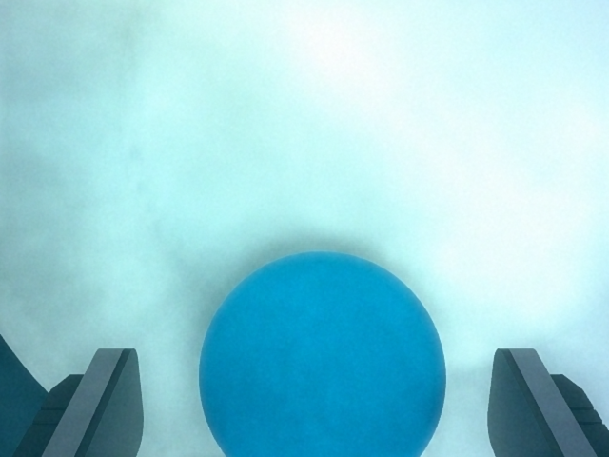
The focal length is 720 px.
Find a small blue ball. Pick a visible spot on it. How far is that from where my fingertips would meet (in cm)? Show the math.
Where the fingertips would meet: pixel (315, 384), depth ≈ 14.7 cm
Small blue ball: pixel (282, 378), depth ≈ 12.4 cm
Forward = object depth - fingertip depth = 12.4 - 14.7 = -2.3 cm
Right of the fingertips ≈ -0.6 cm
Down from the fingertips ≈ -0.6 cm
Straight-line distance = √(forward² + right² + down²) = √((-2.3)² + (-0.6)² + (-0.6)²) = 2.5 cm
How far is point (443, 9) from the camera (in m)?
0.15
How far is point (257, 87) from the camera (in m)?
0.15
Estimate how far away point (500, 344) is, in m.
0.17
